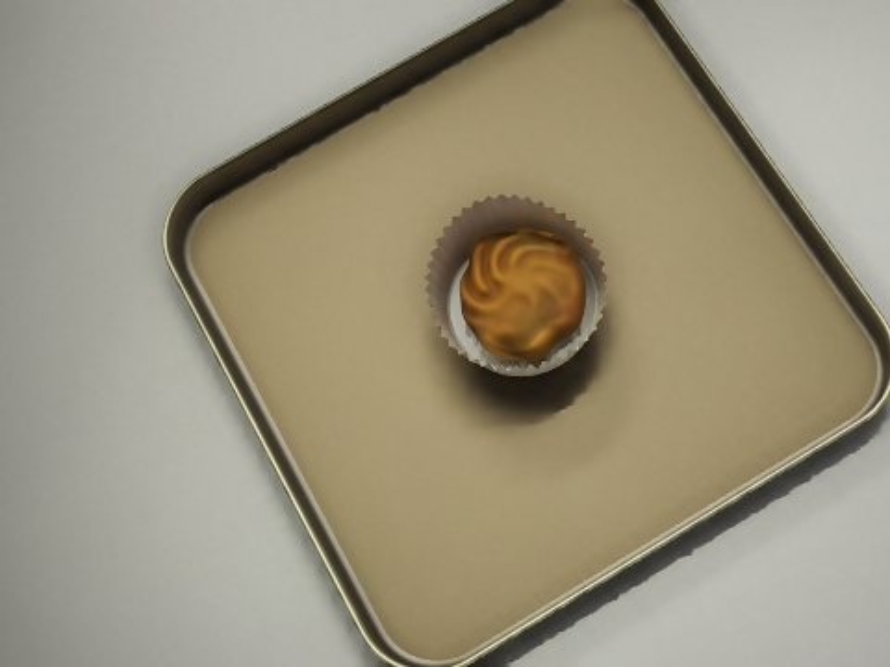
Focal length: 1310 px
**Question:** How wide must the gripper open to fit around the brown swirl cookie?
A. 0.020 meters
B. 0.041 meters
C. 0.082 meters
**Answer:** B. 0.041 meters

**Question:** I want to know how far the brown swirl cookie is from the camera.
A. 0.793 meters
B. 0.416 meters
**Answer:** B. 0.416 meters

